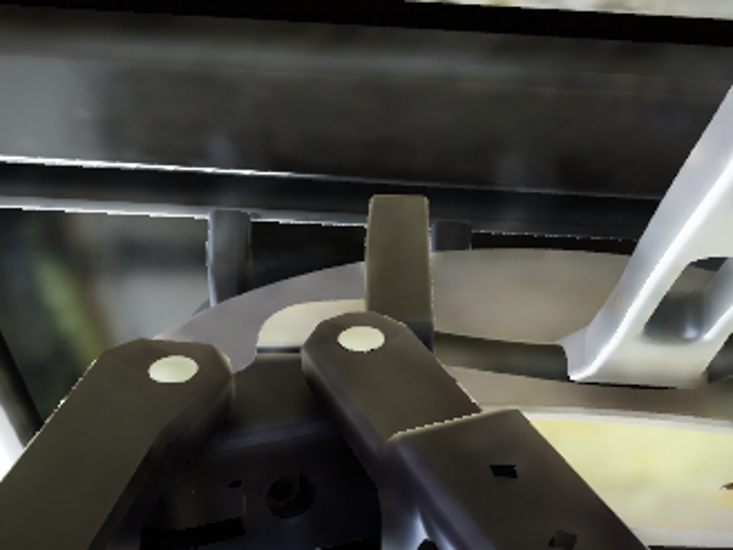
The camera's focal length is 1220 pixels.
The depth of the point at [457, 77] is 9 inches.
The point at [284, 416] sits 5 inches from the camera.
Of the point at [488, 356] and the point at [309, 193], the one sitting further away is the point at [309, 193].
